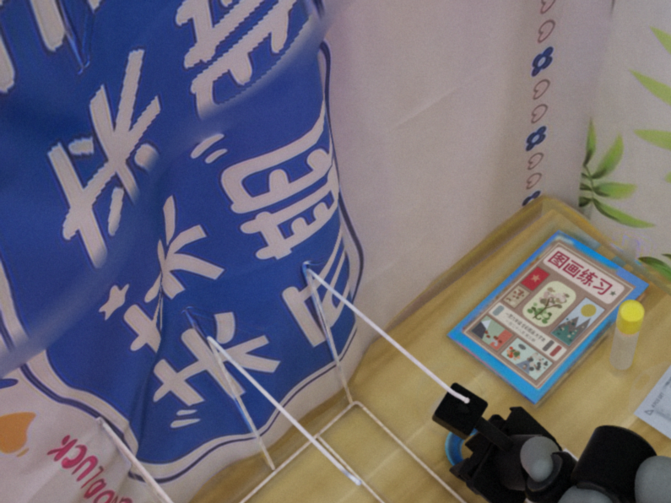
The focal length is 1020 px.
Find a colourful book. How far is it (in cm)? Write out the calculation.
Position in the image: (538, 348)
Edges: (510, 275), (588, 350)
Apparent size = √((588 − 510)² + (350 − 275)²) = 108 px
Actual size ≈ 13.8 cm
Distance from the camera = focal length × actual size / apparent size = 1020 × 13.8 / 108 = 130.3 cm
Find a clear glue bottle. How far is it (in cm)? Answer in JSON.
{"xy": [621, 341], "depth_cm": 114.8}
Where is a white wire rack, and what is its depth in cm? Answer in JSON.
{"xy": [132, 458], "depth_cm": 86.9}
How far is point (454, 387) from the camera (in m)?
1.022
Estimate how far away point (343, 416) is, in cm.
119.2
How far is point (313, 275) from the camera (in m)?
0.957
